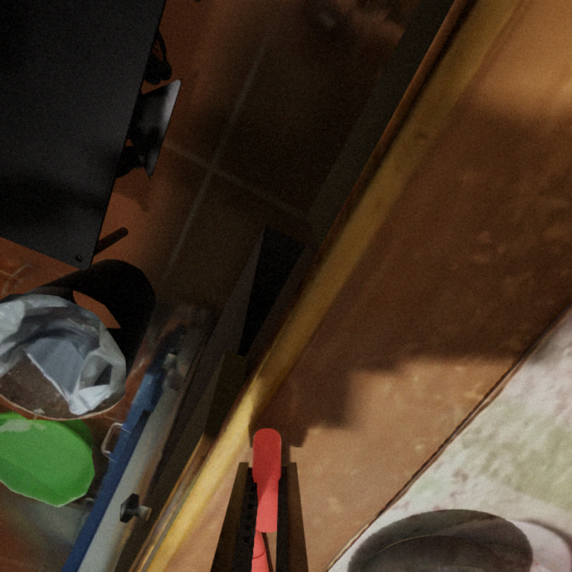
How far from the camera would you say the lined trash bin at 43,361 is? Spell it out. eight hundred three millimetres
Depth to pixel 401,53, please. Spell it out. one hundred sixty-eight millimetres
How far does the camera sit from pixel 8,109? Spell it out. five hundred twenty millimetres
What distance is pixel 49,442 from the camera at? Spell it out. one thousand fifty-two millimetres
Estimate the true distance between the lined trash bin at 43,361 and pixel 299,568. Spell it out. nine hundred three millimetres
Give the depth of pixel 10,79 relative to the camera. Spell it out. five hundred five millimetres
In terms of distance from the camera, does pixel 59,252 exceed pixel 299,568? yes
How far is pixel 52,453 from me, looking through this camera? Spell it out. one thousand fifty-six millimetres
